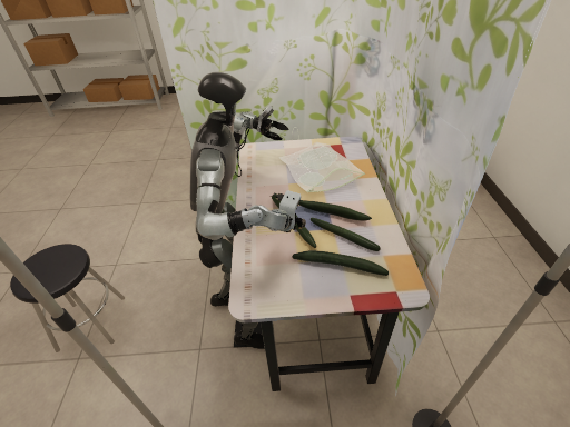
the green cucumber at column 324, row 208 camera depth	1.28m
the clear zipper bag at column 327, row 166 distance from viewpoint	1.38m
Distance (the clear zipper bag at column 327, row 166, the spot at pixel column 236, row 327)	0.97m
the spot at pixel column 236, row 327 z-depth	1.77m
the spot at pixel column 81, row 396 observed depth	1.56m
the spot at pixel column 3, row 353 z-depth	1.73m
